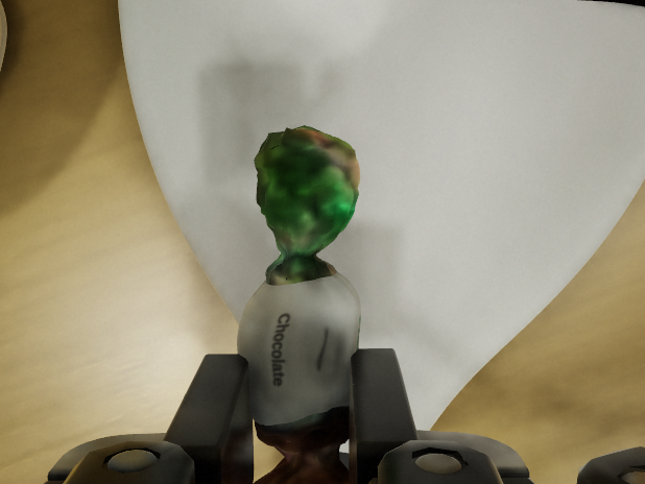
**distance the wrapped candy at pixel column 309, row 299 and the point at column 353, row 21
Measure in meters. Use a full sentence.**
The distance of the wrapped candy at pixel column 309, row 299 from the point at column 353, row 21 is about 0.090 meters.

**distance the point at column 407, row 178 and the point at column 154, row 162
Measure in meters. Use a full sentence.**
The distance of the point at column 407, row 178 from the point at column 154, row 162 is about 0.065 meters.

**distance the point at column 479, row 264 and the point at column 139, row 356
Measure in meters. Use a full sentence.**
The distance of the point at column 479, row 264 from the point at column 139, row 356 is about 0.104 meters.

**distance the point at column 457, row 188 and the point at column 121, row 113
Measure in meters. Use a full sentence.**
The distance of the point at column 457, row 188 from the point at column 121, row 113 is about 0.097 meters.

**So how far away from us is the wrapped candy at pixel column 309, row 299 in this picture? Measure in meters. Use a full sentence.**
Looking through the camera, the wrapped candy at pixel column 309, row 299 is about 0.110 meters away.

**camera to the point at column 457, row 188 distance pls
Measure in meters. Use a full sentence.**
The camera sees the point at column 457, row 188 at a depth of 0.182 meters.

